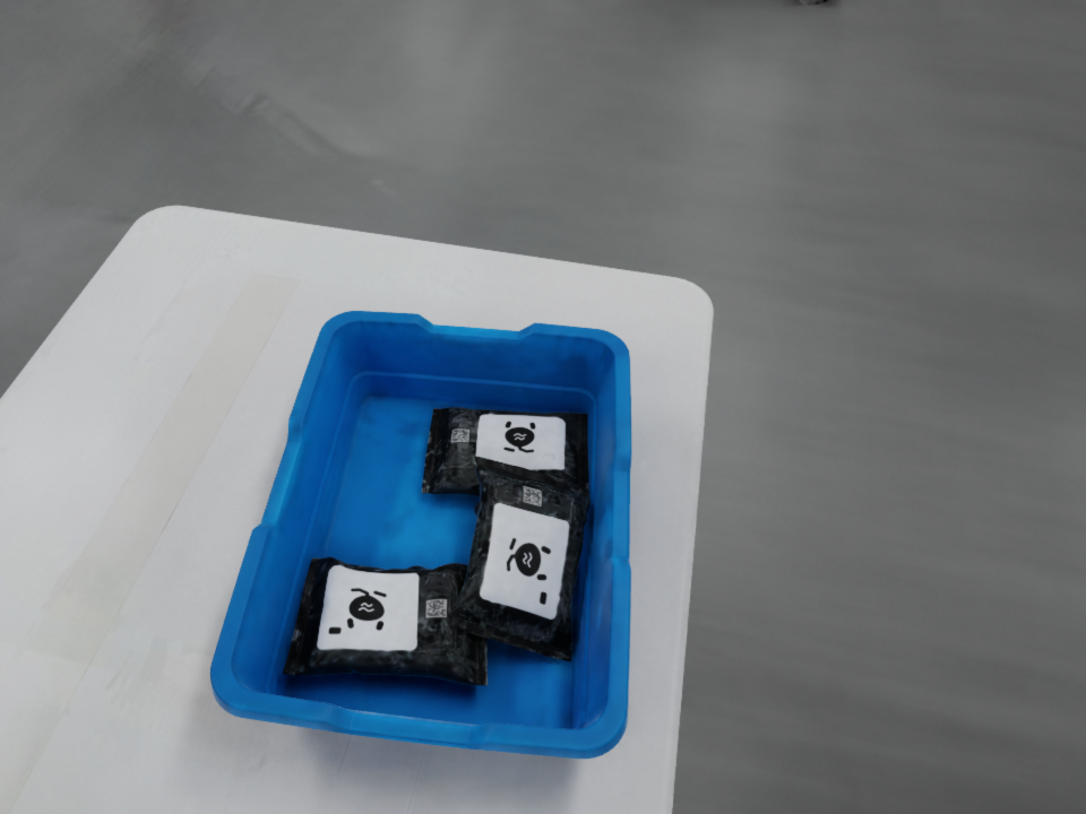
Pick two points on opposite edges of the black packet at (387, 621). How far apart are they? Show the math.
True span ≈ 7.1 cm
Edge pixels: (385, 674), (391, 568)
Apparent span = √((391 - 385)² + (674 - 568)²) = 106 px
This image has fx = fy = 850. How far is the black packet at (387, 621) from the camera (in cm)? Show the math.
Depth = focal length · true span / apparent span = 850 · 7.1 / 106 = 56.9 cm
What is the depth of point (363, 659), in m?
0.539
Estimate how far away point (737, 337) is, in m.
1.787
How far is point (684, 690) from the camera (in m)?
1.314
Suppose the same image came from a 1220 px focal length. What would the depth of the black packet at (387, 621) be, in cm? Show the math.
Depth = focal length · true span / apparent span = 1220 · 7.1 / 106 = 81.7 cm
